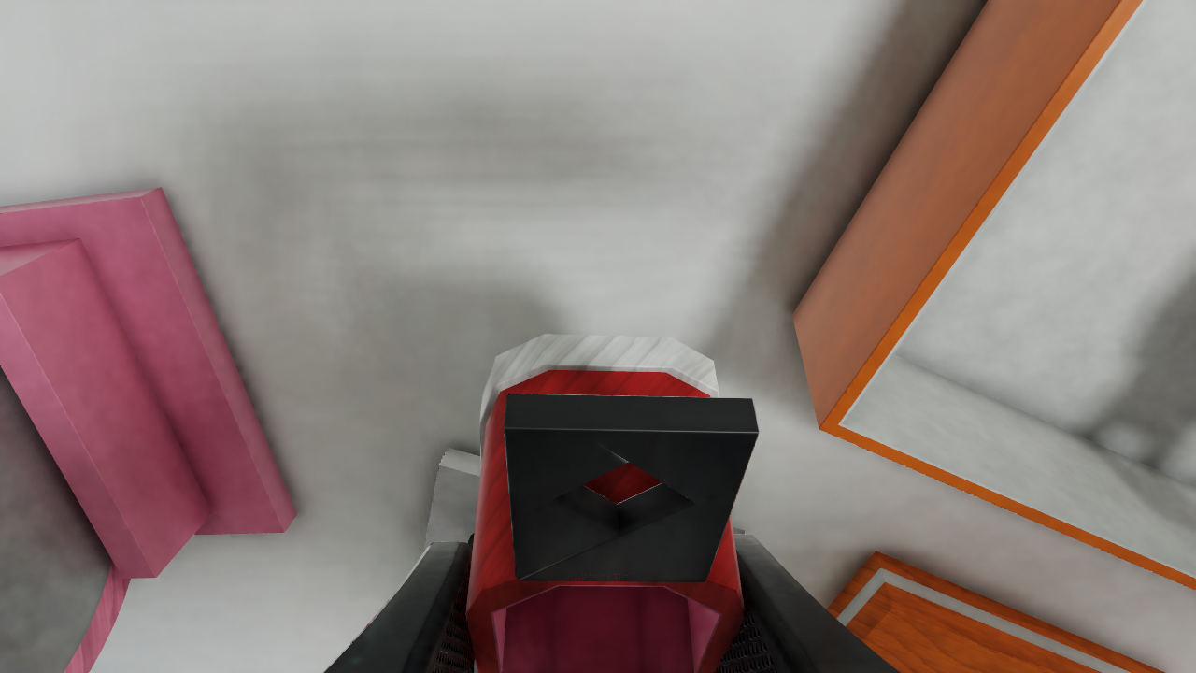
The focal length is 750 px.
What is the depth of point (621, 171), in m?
0.16
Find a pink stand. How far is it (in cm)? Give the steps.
Pixel: (126, 433)
Edge pixels: (49, 200), (189, 538)
Apparent size = √((189 - 49)² + (538 - 200)²) = 366 px
Physical size ≈ 9.3 cm
Distance = focal length × physical size / apparent size = 750 × 9.3 / 366 = 19.1 cm
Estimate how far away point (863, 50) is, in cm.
14.6
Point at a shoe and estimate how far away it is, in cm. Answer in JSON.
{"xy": [561, 541], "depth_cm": 7.8}
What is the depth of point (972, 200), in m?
0.11
